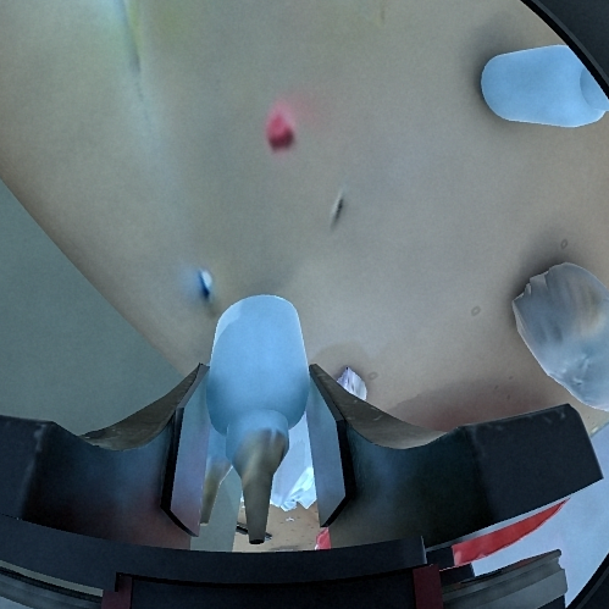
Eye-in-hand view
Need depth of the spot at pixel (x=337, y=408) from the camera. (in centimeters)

9.7 cm

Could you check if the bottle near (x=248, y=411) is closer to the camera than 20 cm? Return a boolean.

true

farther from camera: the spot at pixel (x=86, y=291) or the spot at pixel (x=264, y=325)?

the spot at pixel (x=86, y=291)

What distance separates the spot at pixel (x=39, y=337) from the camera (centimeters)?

14.4 cm

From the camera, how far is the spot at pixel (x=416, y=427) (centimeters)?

7.8 cm

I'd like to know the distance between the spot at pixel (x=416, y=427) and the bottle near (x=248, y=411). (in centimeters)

5.6 cm

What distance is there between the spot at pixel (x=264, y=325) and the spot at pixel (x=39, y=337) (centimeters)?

11.2 cm

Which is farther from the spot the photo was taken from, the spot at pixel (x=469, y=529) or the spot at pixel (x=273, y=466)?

the spot at pixel (x=273, y=466)

